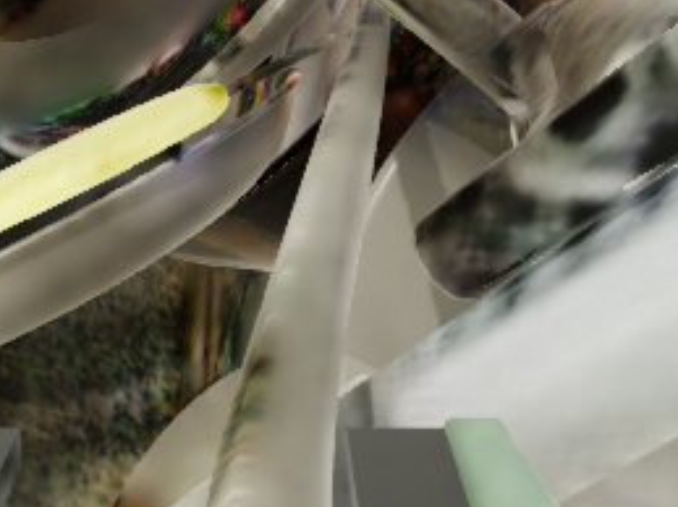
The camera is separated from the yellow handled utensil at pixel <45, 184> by 31 centimetres.
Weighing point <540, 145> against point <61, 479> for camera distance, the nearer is point <540, 145>.
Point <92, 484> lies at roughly 46 centimetres from the camera.
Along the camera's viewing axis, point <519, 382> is 14 centimetres out.
